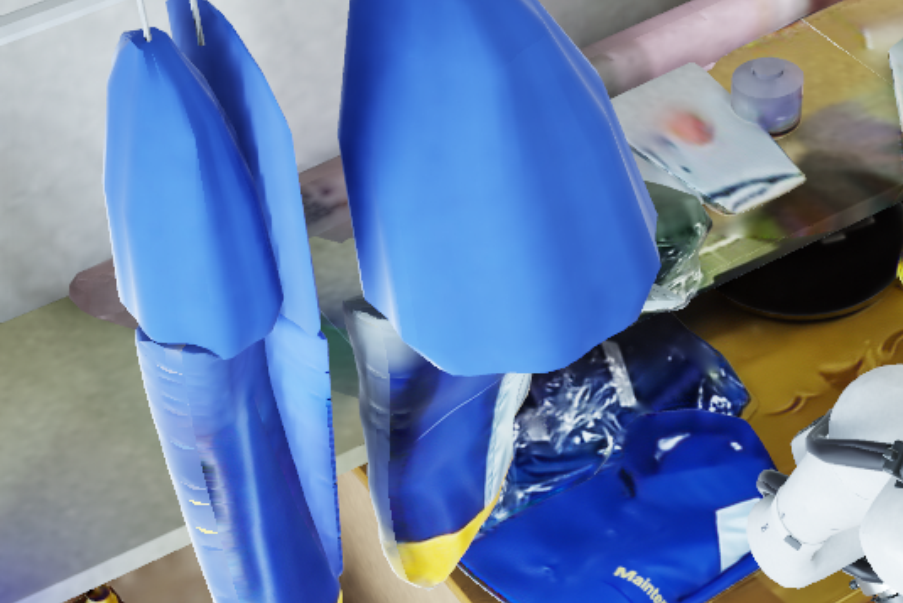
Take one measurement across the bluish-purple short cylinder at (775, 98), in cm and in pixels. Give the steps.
Actual size ≈ 7.9 cm
Edge pixels: (731, 98), (802, 98)
Size in pixels = 802 - 731 = 71 px
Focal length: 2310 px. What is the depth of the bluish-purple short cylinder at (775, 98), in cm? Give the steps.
Distance from the camera = focal length * actual size / size in pixels = 2310 * 7.9 / 71 = 257.0 cm
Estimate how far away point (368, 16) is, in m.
1.807
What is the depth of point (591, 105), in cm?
181.8
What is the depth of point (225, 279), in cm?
178.2
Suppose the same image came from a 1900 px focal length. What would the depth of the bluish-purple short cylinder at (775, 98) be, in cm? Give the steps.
Distance from the camera = focal length * actual size / size in pixels = 1900 * 7.9 / 71 = 211.4 cm
